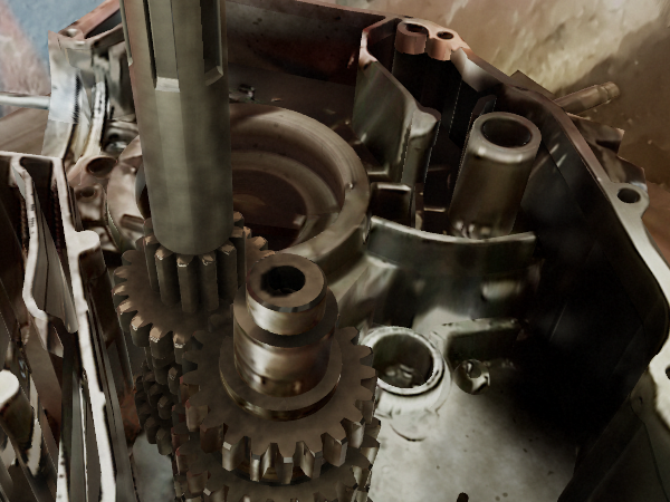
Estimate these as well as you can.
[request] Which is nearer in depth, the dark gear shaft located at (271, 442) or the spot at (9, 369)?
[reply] The dark gear shaft located at (271, 442).
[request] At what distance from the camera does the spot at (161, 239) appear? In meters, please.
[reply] 0.183 m.
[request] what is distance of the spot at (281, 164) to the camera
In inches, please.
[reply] 13.0 in.
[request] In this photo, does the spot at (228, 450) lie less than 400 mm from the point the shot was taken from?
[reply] Yes.
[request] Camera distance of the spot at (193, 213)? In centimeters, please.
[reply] 17.3 cm.
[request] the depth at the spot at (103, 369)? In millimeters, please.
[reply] 203 mm.
